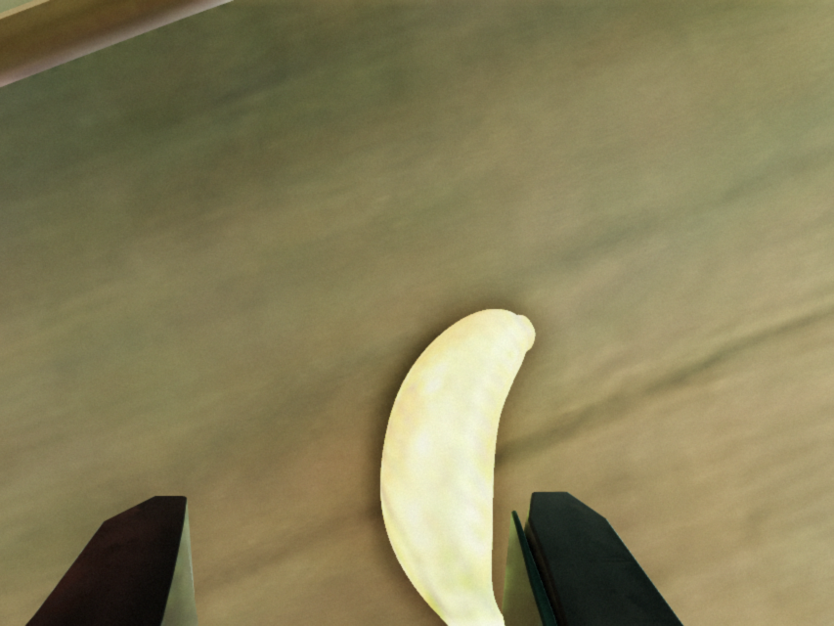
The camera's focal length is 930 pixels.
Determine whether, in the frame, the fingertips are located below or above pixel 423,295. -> below
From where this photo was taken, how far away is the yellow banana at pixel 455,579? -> approx. 0.191 m
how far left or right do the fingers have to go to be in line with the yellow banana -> right 0.023 m
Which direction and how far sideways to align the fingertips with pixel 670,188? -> right 0.073 m
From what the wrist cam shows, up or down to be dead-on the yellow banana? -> down
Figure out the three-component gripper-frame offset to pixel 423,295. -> right 0.018 m, up 0.005 m, forward 0.074 m
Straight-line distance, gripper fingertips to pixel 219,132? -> approx. 0.103 m
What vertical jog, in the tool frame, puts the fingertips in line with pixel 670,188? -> up 0.026 m
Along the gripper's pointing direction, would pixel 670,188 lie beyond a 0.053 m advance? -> yes
